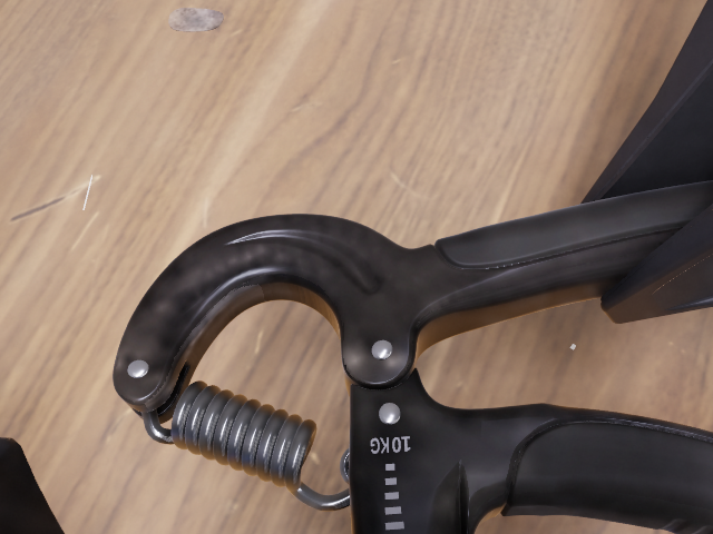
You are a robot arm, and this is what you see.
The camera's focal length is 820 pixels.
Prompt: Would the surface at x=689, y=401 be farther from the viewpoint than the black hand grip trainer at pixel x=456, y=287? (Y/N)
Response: Y

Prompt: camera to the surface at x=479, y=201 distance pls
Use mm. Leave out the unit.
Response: 312

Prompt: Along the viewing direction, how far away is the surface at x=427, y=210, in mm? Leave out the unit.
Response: 312

